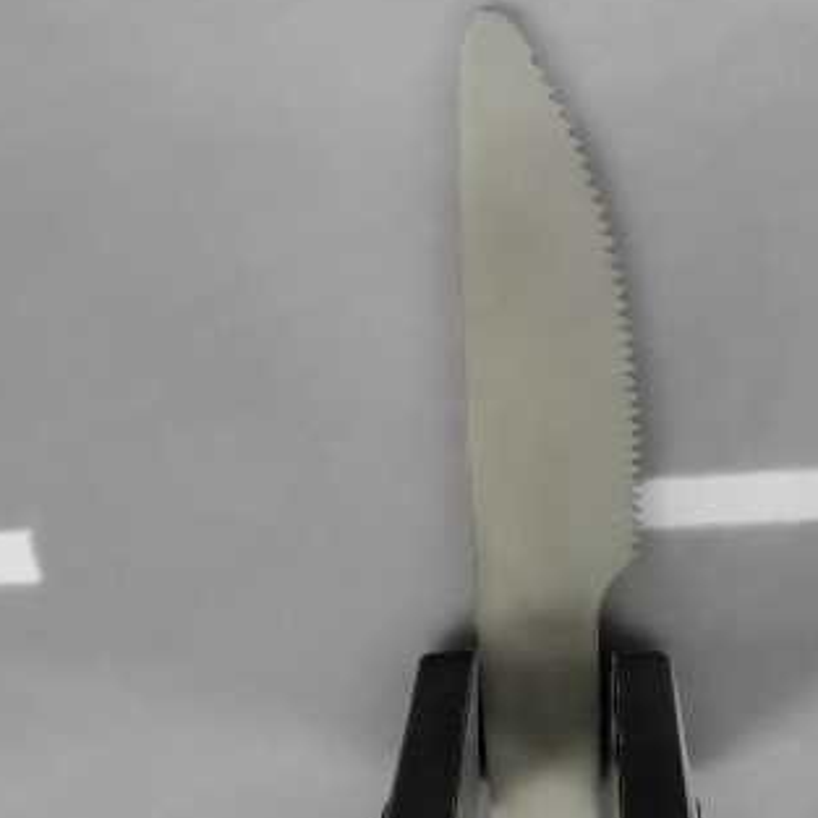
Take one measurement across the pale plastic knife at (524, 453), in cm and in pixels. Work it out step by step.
Actual span ~ 1.7 cm
Edge pixels: (465, 456), (632, 448)
Apparent span = sqrt((632 - 465)**2 + (456 - 448)**2) = 167 px
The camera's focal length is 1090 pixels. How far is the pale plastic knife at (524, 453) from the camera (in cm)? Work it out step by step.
Depth = focal length * actual span / apparent span = 1090 * 1.7 / 167 = 11.1 cm
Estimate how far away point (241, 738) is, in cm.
13.0
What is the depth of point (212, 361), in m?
0.114
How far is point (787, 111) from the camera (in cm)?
10.5
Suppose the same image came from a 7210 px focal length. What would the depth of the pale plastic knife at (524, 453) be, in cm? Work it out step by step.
Depth = focal length * actual span / apparent span = 7210 * 1.7 / 167 = 73.4 cm
